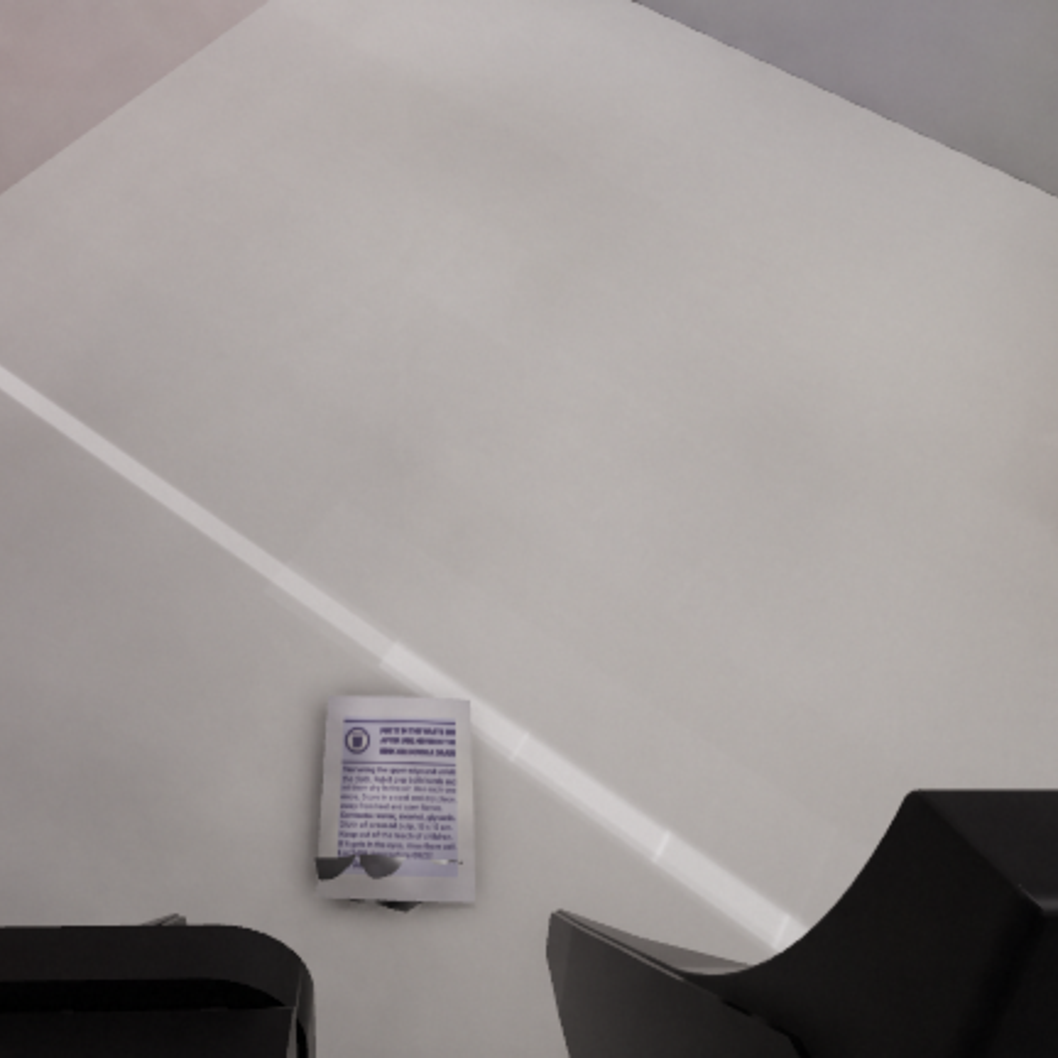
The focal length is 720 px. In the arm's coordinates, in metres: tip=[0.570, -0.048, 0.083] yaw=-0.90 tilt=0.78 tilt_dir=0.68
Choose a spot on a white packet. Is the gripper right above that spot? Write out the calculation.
White packet: pixel (397, 792)
Going straight down, the gripper lands at: (376, 908)
Gap right in the image ≈ 0.004 m
Gap up in the image ≈ 0.030 m
Image right, in the arm's axes = (cos(yaw), sin(yaw)) = (cos(-0.90), sin(-0.90)) = (0.622, -0.783)
Image up, in the arm's axes = (-sin(yaw), cos(yaw)) = (0.783, 0.622)
Move = gap right · image right + gap up · image up = 0.004 · (0.622, -0.783) + 0.030 · (0.783, 0.622) = (0.026, 0.016) m
New position = tip + move = (0.570, -0.048) + (0.026, 0.016) = (0.596, -0.032) m
Distance to move = √(0.026² + 0.016²) = 0.031 m
Lined up (within 0.02 m)? 0.031 ≥ 0.02, so no
